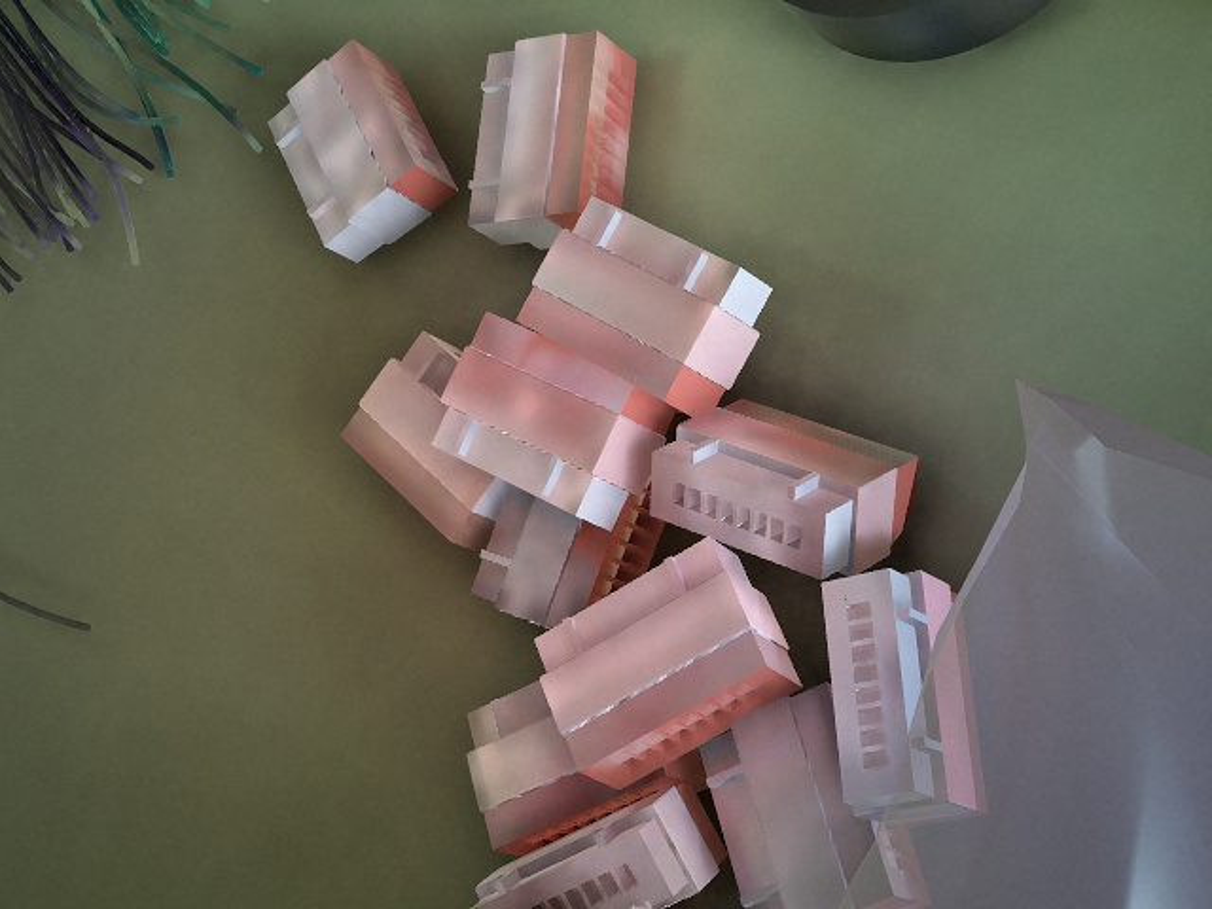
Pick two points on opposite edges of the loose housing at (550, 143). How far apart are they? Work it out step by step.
True span: about 3.4 cm
Edge pixels: (539, 248), (562, 32)
Span in pixels = sqrt((562 - 539)^2 + (248 - 32)^2) = 217 px
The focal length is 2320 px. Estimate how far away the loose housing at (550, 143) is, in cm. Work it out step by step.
Distance from the camera = focal length * true span / span in pixels = 2320 * 3.4 / 217 = 36.4 cm
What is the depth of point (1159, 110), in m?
0.320
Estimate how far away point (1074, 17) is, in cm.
33.1
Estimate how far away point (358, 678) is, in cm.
37.3
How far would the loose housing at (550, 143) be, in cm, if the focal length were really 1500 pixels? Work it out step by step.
Distance from the camera = focal length * true span / span in pixels = 1500 * 3.4 / 217 = 23.5 cm
